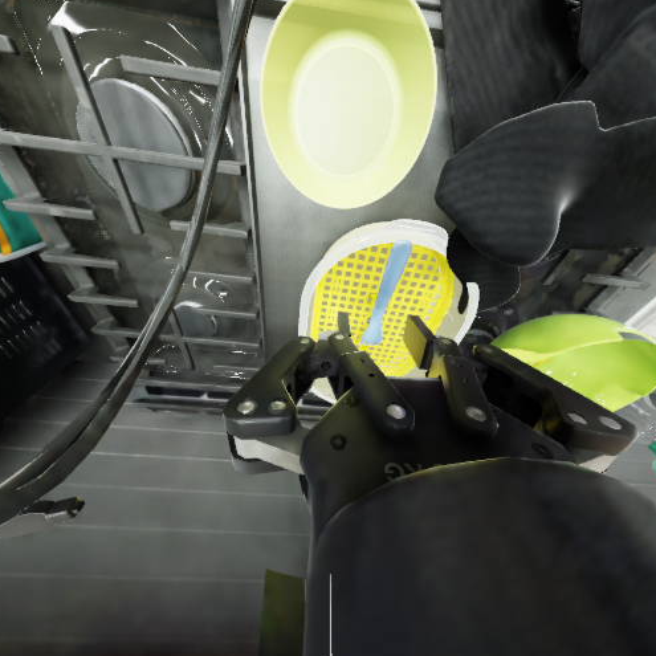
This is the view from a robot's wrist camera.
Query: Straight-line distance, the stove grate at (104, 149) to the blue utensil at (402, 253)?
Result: Just about 0.28m.
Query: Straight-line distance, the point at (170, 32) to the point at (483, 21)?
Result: Just about 0.26m.
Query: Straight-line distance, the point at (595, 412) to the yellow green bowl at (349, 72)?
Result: Just about 0.26m.
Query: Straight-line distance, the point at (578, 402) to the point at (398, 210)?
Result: Just about 0.21m.
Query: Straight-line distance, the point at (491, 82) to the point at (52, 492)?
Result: Just about 0.73m.
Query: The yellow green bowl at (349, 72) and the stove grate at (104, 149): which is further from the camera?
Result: I'd go with the stove grate.
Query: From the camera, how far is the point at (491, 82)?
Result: Roughly 0.17m from the viewpoint.
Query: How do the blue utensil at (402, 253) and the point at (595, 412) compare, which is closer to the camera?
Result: The point at (595, 412), it seems.
